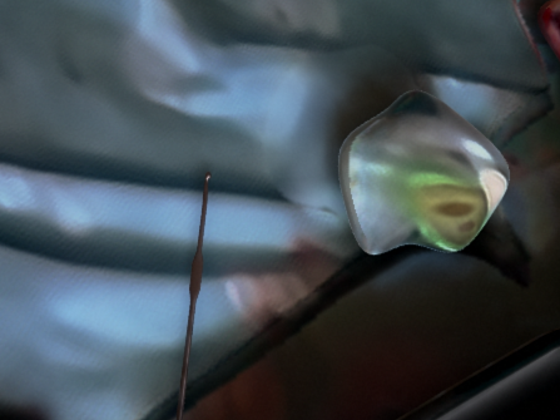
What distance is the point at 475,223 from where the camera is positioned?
207mm

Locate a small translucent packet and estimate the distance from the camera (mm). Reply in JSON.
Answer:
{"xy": [394, 158], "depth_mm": 212}

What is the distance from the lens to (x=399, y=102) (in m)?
0.231

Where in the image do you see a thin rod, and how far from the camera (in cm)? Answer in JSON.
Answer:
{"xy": [194, 285], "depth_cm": 21.6}

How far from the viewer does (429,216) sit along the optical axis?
0.204m

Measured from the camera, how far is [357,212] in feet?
0.696

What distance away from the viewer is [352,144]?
22.2 centimetres
